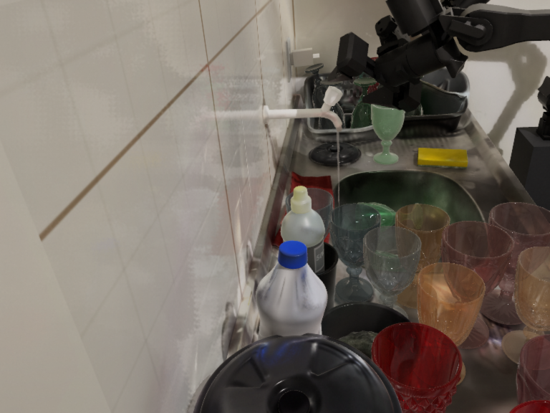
Q1. Depth-wise, which is further back, the clear goblet @ (403, 249) or the spot at (135, 365)?
A1. clear goblet @ (403, 249)

Q2. Could you estimate how far the white tap knob @ (336, 95) is from the camera? Answer in cm. A rough figure will do. Number only.
A2. 87

Q3. Depth ordering question: the spot at (116, 332) in front of the pink goblet @ (479, 249) relative to the camera?
A3. yes

Q4. Give me the range from the camera to the amber goblet @ (455, 289). Answer in cm. A rough figure will do. Number only.
A4. 60

Q5. Compute the depth of the spot at (143, 244) in camera coordinates. Answer in cm. A rough figure will do. Number only.
A5. 35

